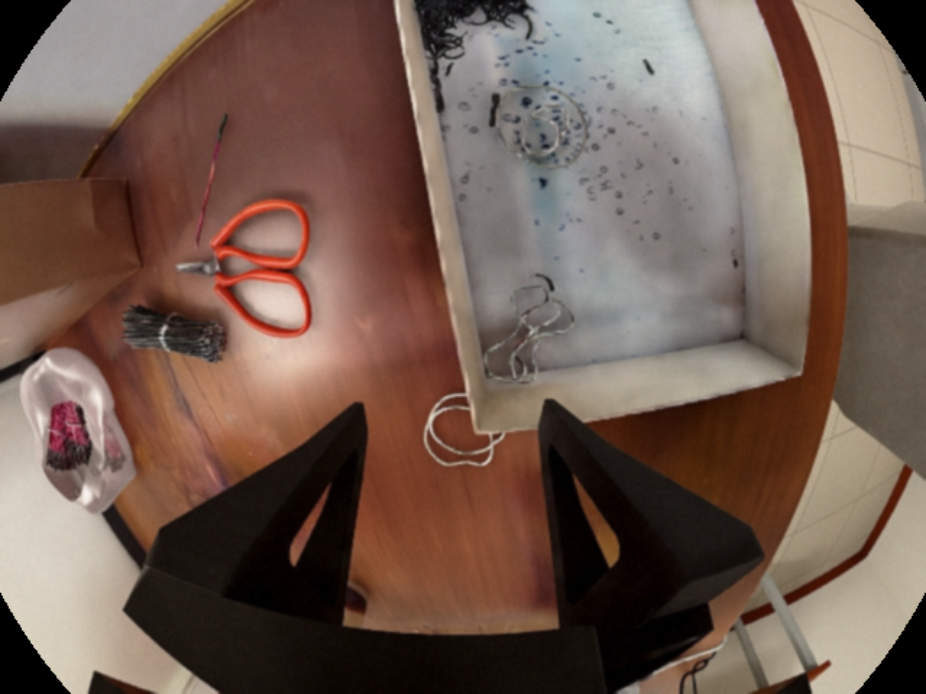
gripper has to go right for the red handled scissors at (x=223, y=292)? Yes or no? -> No.
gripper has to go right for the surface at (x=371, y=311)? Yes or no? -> No.
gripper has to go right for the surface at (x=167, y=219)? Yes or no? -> No.
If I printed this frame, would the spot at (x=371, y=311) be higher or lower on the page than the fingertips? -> Higher.
